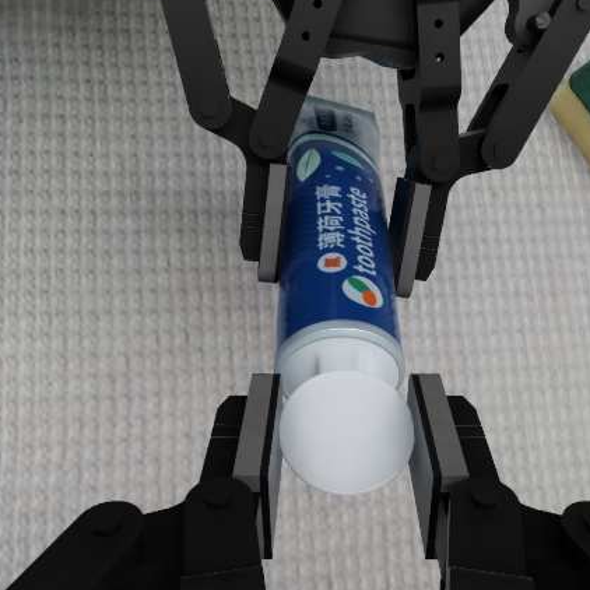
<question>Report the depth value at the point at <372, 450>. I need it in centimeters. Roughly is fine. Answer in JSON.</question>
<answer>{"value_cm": 15}</answer>
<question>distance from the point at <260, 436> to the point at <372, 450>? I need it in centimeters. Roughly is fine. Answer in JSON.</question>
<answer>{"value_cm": 3}</answer>
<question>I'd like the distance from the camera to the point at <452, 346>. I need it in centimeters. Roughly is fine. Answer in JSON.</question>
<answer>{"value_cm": 40}</answer>
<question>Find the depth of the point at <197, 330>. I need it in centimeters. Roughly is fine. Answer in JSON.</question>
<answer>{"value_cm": 38}</answer>
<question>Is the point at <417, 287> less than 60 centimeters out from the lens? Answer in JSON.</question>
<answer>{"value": true}</answer>
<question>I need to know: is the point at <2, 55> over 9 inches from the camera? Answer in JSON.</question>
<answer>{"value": true}</answer>
